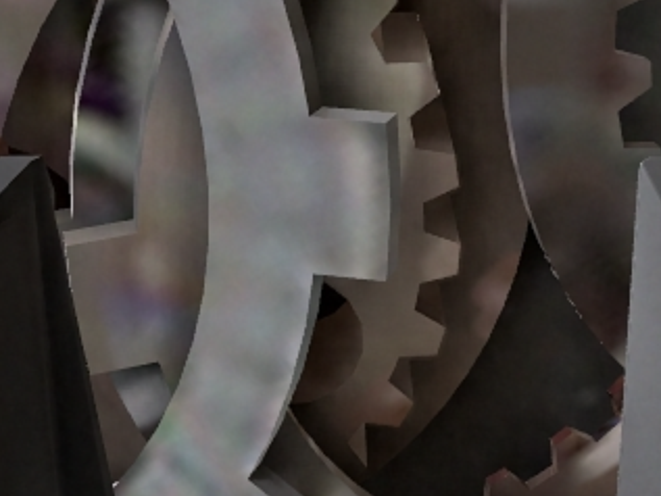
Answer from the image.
The spot at (38, 136) sits 11.7 cm from the camera.
The spot at (51, 455) sits 6.3 cm from the camera.
The spot at (363, 92) sits 11.5 cm from the camera.
The spot at (49, 236) sits 6.2 cm from the camera.
The spot at (46, 442) sits 6.2 cm from the camera.
The spot at (303, 221) sits 10.0 cm from the camera.
The distance between the lens and the spot at (113, 359) is 11.4 cm.
